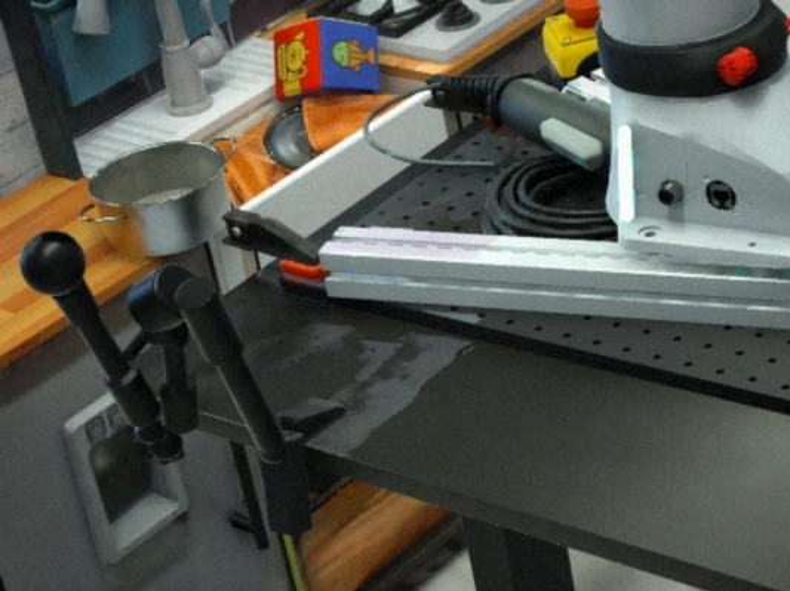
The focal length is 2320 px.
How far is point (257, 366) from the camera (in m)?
1.694
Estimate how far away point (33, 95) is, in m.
2.307
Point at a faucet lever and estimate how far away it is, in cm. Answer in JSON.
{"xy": [208, 52], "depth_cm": 242.7}
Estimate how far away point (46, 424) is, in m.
2.124
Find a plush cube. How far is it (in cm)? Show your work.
Pixel: (340, 62)
Edge pixels: (274, 61), (377, 57)
Apparent size = √((377 - 274)² + (61 - 57)²) = 103 px
Actual size ≈ 11.0 cm
Distance from the camera = focal length × actual size / apparent size = 2320 × 11.0 / 103 = 247.8 cm
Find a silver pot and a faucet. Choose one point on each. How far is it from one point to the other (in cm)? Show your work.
Silver pot: at (184, 179), depth ≈ 224.3 cm
Faucet: at (177, 76), depth ≈ 240.7 cm
Difference across the image ≈ 11.9 cm
Depth difference = 240.7 - 224.3 = 16.4 cm
Total distance = √(difference across the image² + depth difference²) = √(11.9² + 16.4²) = 20.3 cm
